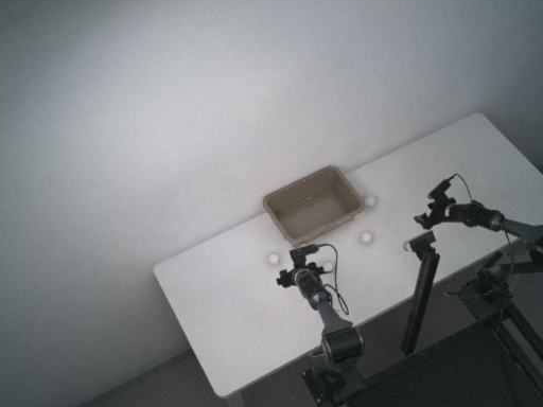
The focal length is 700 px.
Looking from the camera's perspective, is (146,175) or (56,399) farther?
(56,399)

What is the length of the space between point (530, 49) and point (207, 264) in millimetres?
1445

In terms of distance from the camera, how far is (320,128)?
2.32 meters

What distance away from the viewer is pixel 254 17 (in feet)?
5.95

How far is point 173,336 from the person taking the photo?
287.2 cm

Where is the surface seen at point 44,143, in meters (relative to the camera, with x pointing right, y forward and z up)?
(-0.576, 1.776, 0.152)

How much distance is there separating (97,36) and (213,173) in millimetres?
694

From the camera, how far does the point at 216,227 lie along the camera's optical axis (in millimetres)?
2442

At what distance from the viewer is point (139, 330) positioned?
2697 mm

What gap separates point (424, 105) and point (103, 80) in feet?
4.15

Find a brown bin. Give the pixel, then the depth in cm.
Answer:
(292,204), 251.0 cm

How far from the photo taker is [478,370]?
2.12 meters

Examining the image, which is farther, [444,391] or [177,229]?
[177,229]

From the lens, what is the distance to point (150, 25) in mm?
1671

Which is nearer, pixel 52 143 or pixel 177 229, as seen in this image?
pixel 52 143

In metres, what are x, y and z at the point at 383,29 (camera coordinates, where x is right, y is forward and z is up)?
(0.337, 2.103, 0.526)

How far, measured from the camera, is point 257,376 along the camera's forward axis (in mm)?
2164

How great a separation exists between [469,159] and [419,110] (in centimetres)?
27.1
